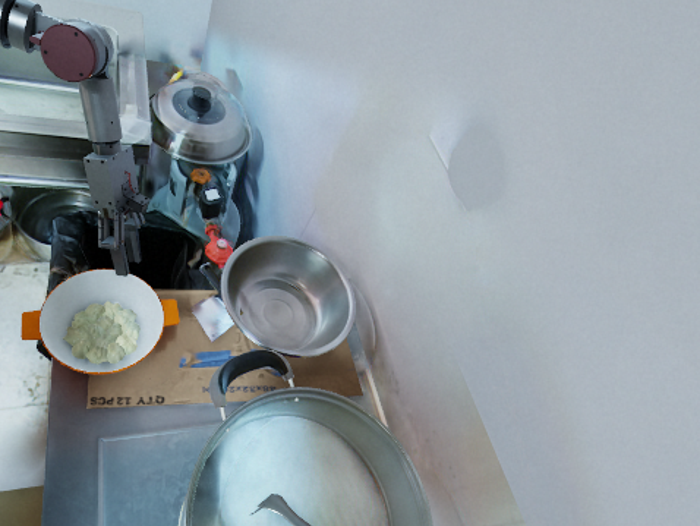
the orange white bowl at column 51, row 309 depth value	71 centimetres
farther from viewpoint the empty steel bowl at column 308, row 296 vs the spot at column 195, row 93	The spot at column 195, row 93
the spot at column 123, row 21 depth estimate	132 centimetres
depth at the flat silvery square at column 204, row 314	87 centimetres
estimated depth of the large steel lid at column 204, row 104	127 centimetres
